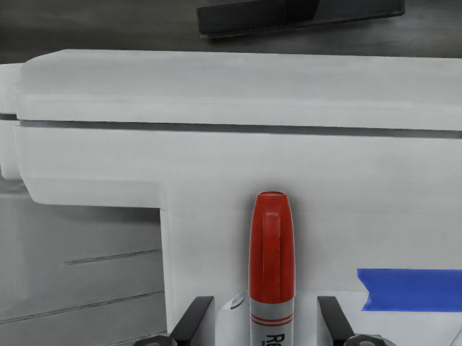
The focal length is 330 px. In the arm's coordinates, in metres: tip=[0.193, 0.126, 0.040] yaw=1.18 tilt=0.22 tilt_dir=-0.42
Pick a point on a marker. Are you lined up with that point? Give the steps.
Marker: at (271, 326)
Where the gripper would land: (267, 293)
Error right in the image ≈ 0.002 m
Error up in the image ≈ -0.020 m
Image right, in the arm's axes = (cos(yaw), sin(yaw)) = (cos(1.18), sin(1.18)) = (0.381, 0.925)
Image up, in the arm's axes = (-sin(yaw), cos(yaw)) = (-0.925, 0.381)
Move = error right * image right + error up * image up = 0.002 * (0.381, 0.925) + (-0.020) * (-0.925, 0.381) = (0.019, -0.006) m
Target = tip + move = (0.193, 0.126) + (0.019, -0.006) = (0.212, 0.120) m
Length of the move = sqrt(0.019^2 + (-0.006)^2) = 0.01992 m
Lined up (within 0.02 m)? 0.01992 < 0.02, so yes
